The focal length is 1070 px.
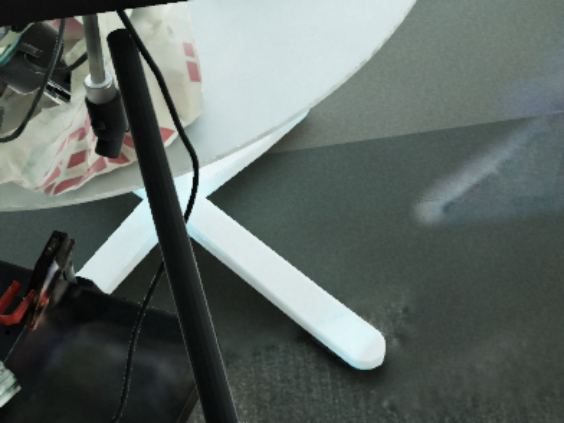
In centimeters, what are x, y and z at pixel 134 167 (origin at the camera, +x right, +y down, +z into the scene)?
(-15.9, -4.8, 115.0)

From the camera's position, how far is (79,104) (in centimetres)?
97.3

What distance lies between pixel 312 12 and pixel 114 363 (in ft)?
1.605

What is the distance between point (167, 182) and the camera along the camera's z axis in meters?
0.628

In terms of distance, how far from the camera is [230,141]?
115.5 cm

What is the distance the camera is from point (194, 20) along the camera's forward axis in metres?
1.269

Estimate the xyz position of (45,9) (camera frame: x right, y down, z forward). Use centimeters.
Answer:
(-14.4, -12.3, 64.3)

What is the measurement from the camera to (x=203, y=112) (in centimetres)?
118.3

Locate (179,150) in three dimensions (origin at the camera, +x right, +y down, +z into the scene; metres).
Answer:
(-0.112, -0.067, 1.157)

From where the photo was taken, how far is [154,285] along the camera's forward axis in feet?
2.731

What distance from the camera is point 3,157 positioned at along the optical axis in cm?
100.0

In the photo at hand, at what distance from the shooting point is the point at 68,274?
1.084m

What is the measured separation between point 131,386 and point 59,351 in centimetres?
8.4

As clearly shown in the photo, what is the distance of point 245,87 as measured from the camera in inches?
47.17
